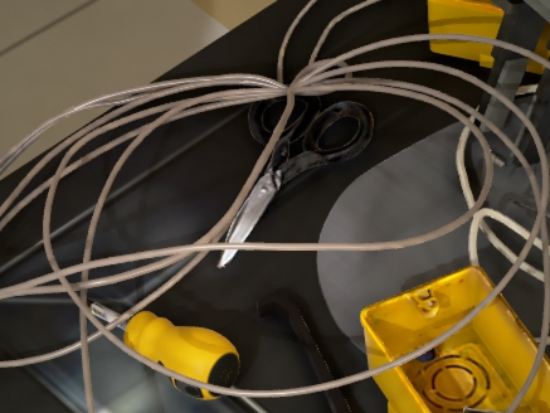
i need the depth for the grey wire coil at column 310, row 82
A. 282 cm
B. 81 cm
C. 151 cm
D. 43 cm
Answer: C
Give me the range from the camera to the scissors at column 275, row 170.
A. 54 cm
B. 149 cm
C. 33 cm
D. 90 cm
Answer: B
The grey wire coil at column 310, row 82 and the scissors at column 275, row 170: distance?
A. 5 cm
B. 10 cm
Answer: A
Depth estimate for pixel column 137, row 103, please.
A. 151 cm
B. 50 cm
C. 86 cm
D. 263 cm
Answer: A
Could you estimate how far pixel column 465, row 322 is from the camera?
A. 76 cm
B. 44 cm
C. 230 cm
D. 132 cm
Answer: D
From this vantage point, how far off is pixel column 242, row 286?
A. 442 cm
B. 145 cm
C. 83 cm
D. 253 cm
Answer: B
